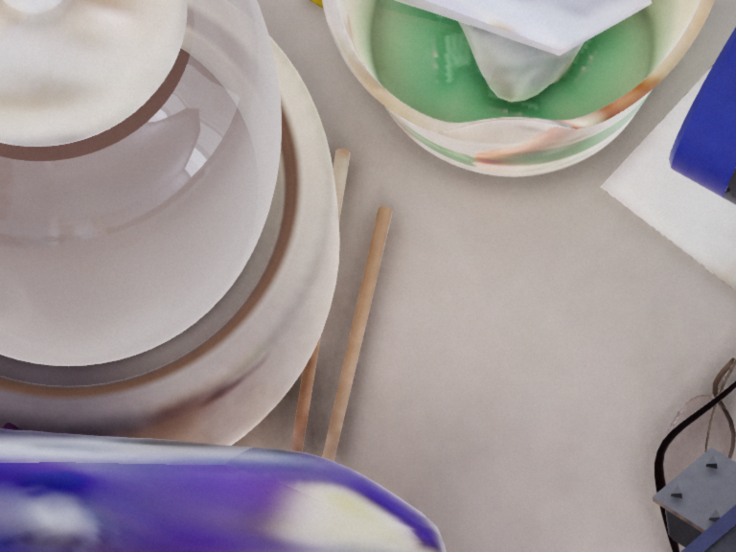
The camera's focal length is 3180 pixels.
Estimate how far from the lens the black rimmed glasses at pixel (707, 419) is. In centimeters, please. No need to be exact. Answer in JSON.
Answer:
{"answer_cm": 111}
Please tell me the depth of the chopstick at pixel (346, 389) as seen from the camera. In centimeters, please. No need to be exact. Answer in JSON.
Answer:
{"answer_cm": 111}
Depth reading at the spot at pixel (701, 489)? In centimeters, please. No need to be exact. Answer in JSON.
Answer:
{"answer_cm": 98}
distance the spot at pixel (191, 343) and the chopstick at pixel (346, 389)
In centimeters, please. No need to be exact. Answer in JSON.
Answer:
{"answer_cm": 9}
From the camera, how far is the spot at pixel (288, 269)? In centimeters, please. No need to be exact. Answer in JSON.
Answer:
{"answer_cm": 104}
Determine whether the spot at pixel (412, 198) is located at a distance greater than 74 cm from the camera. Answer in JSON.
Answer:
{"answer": true}
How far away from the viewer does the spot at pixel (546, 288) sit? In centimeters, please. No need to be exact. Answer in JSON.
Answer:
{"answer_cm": 114}
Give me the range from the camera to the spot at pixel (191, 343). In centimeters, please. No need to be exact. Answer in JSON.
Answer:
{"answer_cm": 104}
